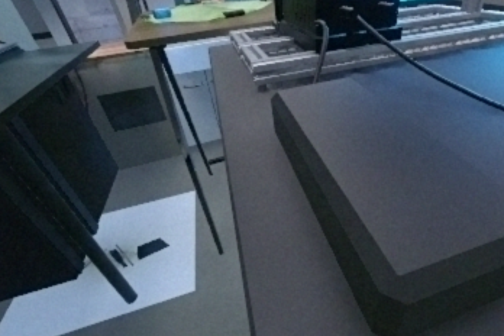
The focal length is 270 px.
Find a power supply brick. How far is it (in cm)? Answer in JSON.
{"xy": [404, 210], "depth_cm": 8.8}
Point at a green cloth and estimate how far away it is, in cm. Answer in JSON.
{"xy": [233, 12], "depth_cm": 58.0}
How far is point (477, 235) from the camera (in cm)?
7.8
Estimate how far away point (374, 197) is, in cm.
9.3
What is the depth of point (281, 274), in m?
0.109
